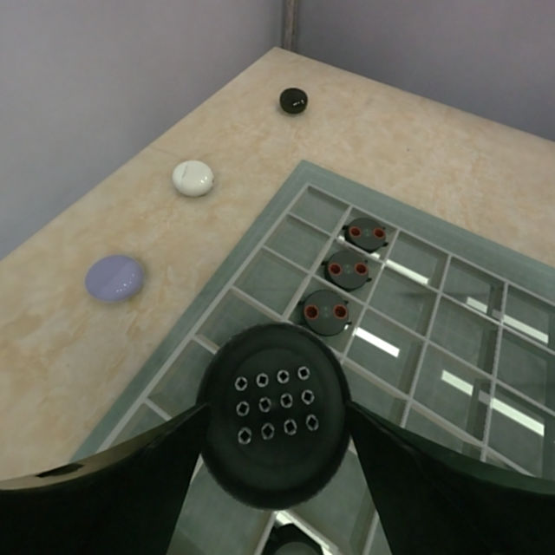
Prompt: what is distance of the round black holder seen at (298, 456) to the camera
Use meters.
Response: The round black holder seen at (298, 456) sits 0.120 m from the camera.

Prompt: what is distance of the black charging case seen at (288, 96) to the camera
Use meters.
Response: The black charging case seen at (288, 96) sits 0.299 m from the camera.

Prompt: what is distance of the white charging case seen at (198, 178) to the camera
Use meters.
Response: The white charging case seen at (198, 178) sits 0.227 m from the camera.

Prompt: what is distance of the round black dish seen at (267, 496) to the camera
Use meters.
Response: The round black dish seen at (267, 496) sits 0.115 m from the camera.

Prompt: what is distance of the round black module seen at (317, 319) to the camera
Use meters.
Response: The round black module seen at (317, 319) sits 0.173 m from the camera.

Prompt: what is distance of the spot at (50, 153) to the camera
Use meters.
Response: The spot at (50, 153) sits 0.210 m from the camera.

